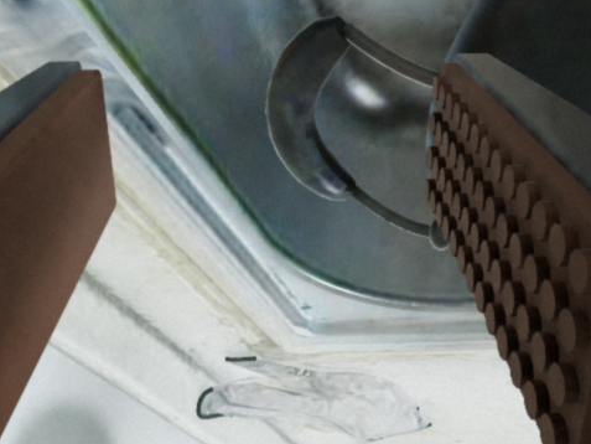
Query: Okay, how far behind pixel <461, 81> does pixel <434, 16> sit? Round it.
Result: By about 33 centimetres.
Query: For this image, determine the depth of pixel <40, 217>. Round it.
Result: Pixel <40, 217> sits about 7 centimetres away.
Query: What is the depth value of pixel <131, 347>? Round it.
Result: The depth is 45 centimetres.
Query: Which one's nearer, pixel <146, 46> or pixel <461, 239>?
Result: That would be pixel <461, 239>.
Query: What distance is there between pixel <461, 239> and pixel <55, 269>? Round it.
Result: Approximately 5 centimetres.
Query: So how far is pixel <146, 46> from pixel <40, 217>? Round it.
Result: They're about 22 centimetres apart.
